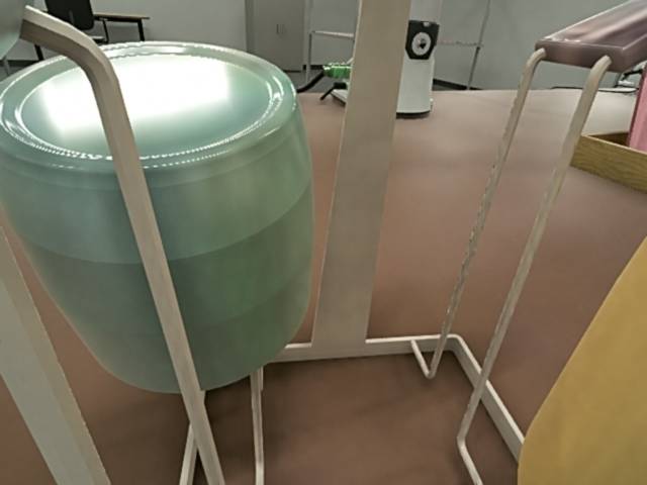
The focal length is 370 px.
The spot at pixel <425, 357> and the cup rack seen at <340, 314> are 56 mm apart.
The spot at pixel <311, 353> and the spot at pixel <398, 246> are 131 mm apart.
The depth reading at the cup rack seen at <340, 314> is 167 mm.
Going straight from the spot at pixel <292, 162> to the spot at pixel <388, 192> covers 309 mm.
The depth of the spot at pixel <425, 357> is 189 mm.
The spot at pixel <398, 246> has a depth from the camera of 283 mm.
